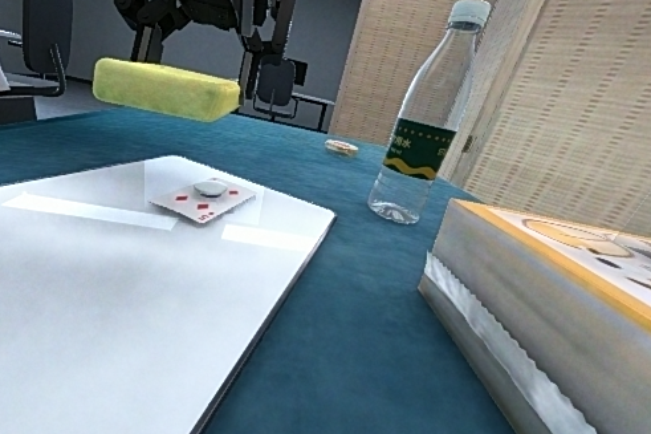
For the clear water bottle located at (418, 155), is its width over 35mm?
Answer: yes
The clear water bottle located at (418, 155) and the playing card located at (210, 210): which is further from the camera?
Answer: clear water bottle
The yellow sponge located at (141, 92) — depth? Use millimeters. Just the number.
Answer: 150
